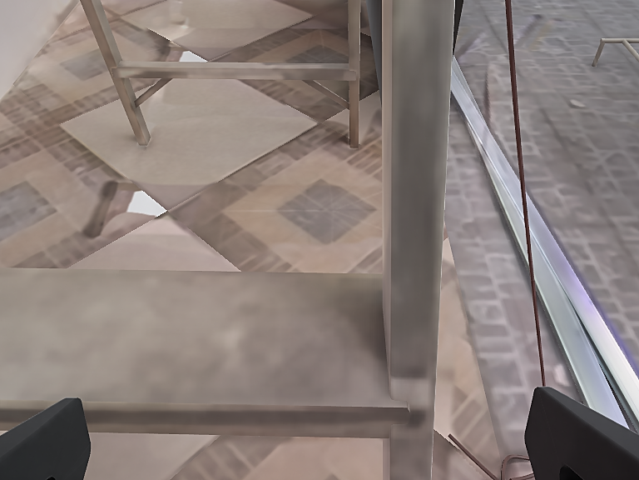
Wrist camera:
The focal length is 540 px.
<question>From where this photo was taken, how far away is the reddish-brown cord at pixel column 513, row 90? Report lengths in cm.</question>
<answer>33.9</answer>
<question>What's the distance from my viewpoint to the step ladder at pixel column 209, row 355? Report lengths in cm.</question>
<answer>26.2</answer>
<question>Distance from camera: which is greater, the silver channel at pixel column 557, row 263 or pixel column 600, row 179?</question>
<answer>pixel column 600, row 179</answer>
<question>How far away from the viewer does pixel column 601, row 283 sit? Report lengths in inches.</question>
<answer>34.7</answer>
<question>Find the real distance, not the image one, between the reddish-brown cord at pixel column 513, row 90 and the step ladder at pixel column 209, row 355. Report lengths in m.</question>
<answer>0.241</answer>
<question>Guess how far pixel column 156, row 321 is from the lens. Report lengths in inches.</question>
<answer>10.9</answer>
